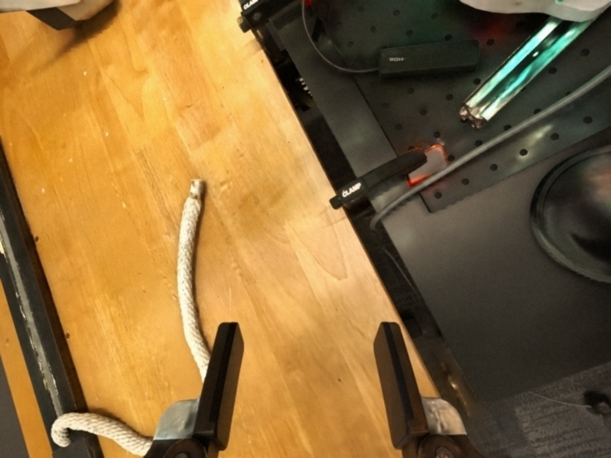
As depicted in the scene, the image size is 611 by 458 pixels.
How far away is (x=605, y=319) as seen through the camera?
0.229 m

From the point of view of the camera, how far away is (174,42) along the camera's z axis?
36.7 cm

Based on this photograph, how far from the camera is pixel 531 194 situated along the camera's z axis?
24.6 centimetres

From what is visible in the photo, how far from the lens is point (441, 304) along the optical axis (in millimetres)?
263

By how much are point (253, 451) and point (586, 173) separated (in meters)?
0.438

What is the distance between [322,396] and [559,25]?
15.74 inches

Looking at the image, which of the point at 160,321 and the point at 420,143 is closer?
the point at 420,143

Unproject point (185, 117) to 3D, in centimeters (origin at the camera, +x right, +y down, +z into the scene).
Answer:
(-15.7, -14.6, 36.0)

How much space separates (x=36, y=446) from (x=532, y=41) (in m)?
0.788

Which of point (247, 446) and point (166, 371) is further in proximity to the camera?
point (166, 371)

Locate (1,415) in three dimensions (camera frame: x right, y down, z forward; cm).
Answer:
(-58.3, 35.8, 52.8)

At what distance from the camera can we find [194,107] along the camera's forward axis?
1.169ft

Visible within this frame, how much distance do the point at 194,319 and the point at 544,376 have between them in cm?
35.8

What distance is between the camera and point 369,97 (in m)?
0.276

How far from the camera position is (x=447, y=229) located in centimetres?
26.3

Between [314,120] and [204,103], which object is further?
[314,120]

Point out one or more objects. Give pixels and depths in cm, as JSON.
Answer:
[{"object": "white rope", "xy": [186, 294], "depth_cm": 33.7}, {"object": "small black box", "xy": [457, 61], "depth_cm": 24.3}]

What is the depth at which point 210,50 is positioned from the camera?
0.351m
